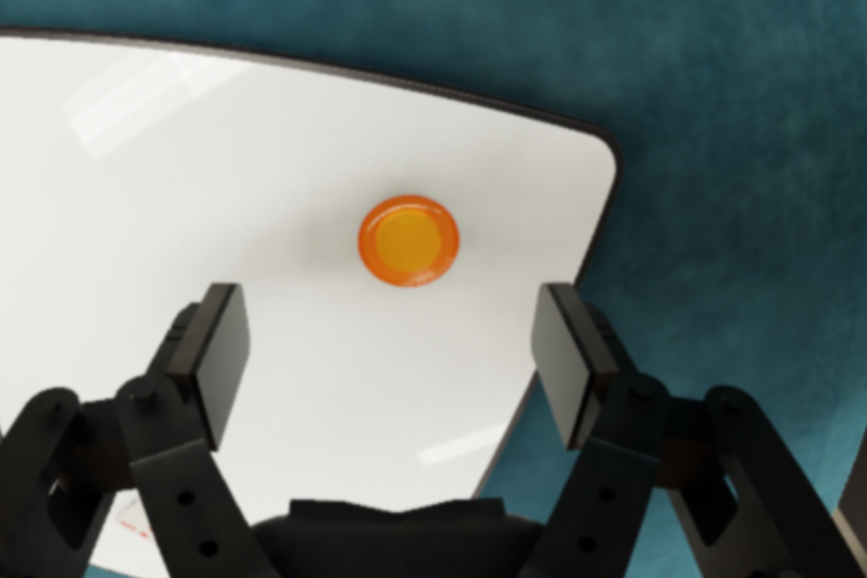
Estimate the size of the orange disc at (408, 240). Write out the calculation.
Physical span: about 2.8 cm
Endpoints: (358, 240), (459, 240)
Span in the image = 459 - 358 = 101 px
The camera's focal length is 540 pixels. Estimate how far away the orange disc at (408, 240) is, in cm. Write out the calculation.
Depth = focal length * physical span / span in the image = 540 * 2.8 / 101 = 15.0 cm
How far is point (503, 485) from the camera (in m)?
0.219
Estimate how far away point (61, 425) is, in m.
0.078
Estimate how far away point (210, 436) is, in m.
0.102
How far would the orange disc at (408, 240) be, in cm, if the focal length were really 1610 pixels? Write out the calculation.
Depth = focal length * physical span / span in the image = 1610 * 2.8 / 101 = 44.6 cm
